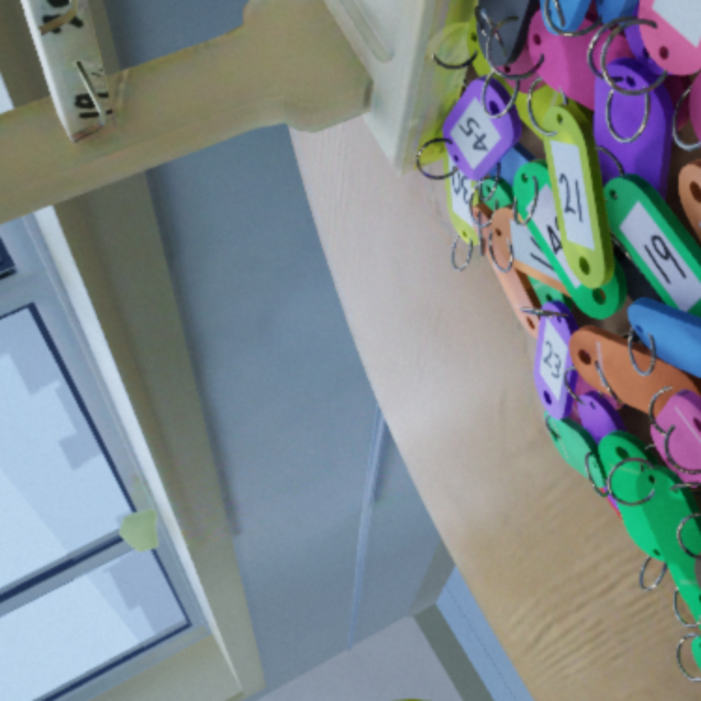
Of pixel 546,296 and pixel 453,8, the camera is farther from pixel 546,296.
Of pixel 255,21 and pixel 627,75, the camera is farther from pixel 255,21.
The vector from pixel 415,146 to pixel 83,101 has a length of 10.3 centimetres.
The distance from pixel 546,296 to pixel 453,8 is 9.2 centimetres.
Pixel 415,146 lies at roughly 32.8 centimetres from the camera.
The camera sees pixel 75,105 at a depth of 29.6 centimetres.
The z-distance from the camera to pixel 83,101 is 29.7 centimetres.
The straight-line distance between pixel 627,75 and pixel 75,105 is 15.8 centimetres.
